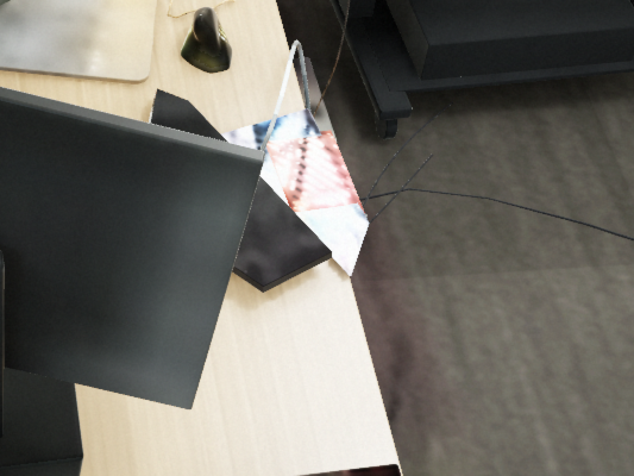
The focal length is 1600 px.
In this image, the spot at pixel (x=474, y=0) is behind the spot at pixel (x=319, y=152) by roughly 1.10 m.
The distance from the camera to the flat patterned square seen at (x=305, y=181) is 2.10 m.
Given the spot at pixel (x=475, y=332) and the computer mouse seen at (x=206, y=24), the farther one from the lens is the spot at pixel (x=475, y=332).
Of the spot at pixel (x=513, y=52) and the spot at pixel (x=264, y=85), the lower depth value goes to the spot at pixel (x=264, y=85).
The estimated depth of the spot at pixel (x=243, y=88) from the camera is 2.22 m.
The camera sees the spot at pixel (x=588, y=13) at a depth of 3.26 m.
